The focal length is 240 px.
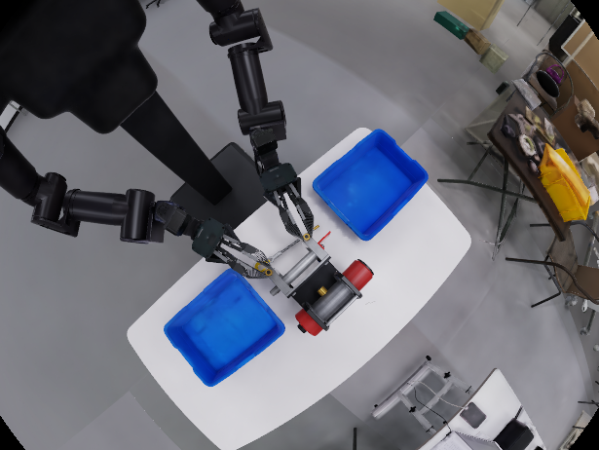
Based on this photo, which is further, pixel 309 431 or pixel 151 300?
pixel 151 300

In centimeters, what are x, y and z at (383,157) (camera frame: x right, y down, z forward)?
(29.2, -23.5, 79.1)

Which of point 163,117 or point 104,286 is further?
point 104,286

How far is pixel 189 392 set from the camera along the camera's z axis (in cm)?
63.8

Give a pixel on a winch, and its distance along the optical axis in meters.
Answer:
[321, 309], 0.529 meters

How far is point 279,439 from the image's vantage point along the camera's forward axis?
120.1 centimetres

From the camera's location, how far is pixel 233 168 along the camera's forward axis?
1393 mm

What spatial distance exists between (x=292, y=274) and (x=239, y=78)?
495mm

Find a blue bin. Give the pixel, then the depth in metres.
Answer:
(348, 182), 0.774 metres

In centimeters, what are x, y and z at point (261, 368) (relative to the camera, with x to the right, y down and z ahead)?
(-11.7, 44.5, 65.8)

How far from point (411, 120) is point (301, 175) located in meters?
1.416

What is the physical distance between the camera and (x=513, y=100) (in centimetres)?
88.3

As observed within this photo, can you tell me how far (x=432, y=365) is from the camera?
3.832ft

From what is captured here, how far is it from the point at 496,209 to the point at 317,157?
1.490 metres

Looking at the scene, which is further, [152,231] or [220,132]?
[220,132]

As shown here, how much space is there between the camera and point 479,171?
1.563 m

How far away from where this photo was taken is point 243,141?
1.660 m

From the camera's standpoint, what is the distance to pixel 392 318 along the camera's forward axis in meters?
0.680

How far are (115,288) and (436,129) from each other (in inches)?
111.59
